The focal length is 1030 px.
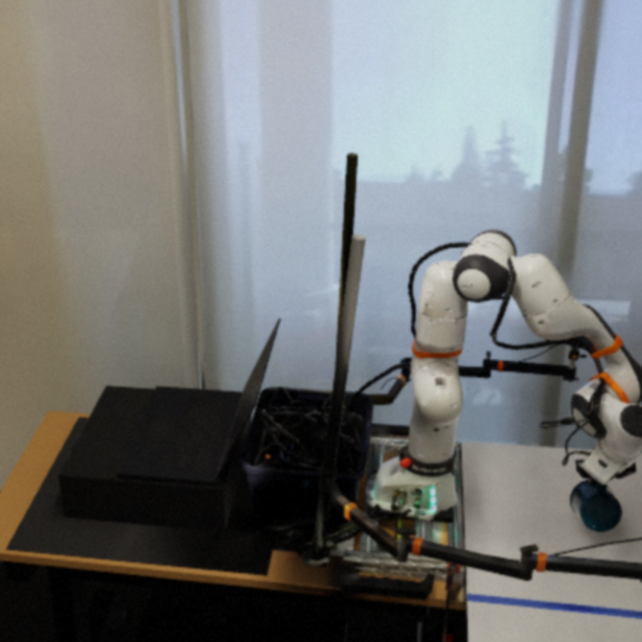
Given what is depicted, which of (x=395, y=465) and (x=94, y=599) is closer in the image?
(x=395, y=465)

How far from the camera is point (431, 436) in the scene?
2.44 m

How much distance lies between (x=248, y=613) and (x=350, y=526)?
74.6cm

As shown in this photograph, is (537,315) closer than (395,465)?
Yes

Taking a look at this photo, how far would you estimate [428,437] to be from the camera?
244.1 centimetres

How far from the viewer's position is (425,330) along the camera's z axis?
232.8 centimetres

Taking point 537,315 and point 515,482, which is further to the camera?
point 515,482

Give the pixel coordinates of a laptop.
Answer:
(184, 448)

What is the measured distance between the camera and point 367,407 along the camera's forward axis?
8.851 ft

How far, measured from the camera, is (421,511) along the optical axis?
2.52 metres

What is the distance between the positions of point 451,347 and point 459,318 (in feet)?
0.24

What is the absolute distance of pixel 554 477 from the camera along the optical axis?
9.005 feet

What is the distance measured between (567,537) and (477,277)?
76.4cm

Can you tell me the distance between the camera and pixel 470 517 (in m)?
2.60

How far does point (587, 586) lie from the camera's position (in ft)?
7.84

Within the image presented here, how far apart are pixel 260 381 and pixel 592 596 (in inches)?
34.69

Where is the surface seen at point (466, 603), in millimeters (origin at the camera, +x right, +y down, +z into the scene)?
(322, 627, 2334)

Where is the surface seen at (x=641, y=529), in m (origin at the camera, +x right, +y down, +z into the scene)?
(0.769, 0.504, 2.566)

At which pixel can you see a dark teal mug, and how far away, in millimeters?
(593,509), 2480 millimeters
